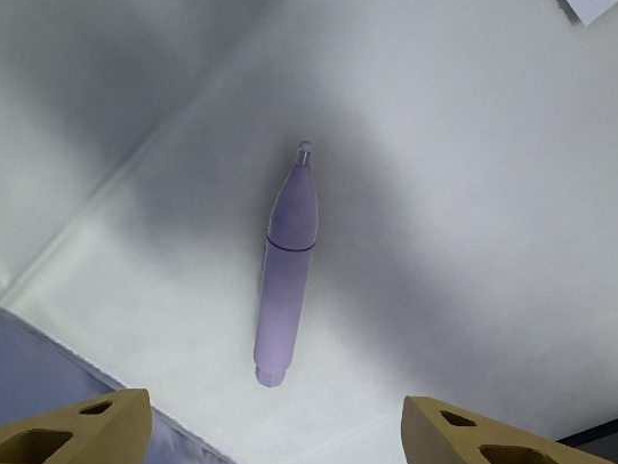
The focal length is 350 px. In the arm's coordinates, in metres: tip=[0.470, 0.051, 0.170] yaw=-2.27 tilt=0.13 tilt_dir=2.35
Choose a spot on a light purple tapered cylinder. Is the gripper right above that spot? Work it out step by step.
Light purple tapered cylinder: pixel (269, 356)
Going straight down, the gripper lands at: (279, 255)
Error right in the image ≈ -0.006 m
Error up in the image ≈ -0.060 m
Image right, in the arm's axes = (cos(yaw), sin(yaw)) = (cos(-2.27), sin(-2.27)) = (-0.644, -0.765)
Image up, in the arm's axes = (-sin(yaw), cos(yaw)) = (0.765, -0.644)
Move = error right × image right + error up × image up = -0.006 × (-0.644, -0.765) + (-0.060) × (0.765, -0.644) = (-0.042, 0.043) m
Goal = tip + move = (0.470, 0.051) + (-0.042, 0.043) = (0.428, 0.094) m
Distance to move = √((-0.042)² + 0.043²) = 0.060 m
Lined up (within 0.02 m)? 0.060 ≥ 0.02, so no
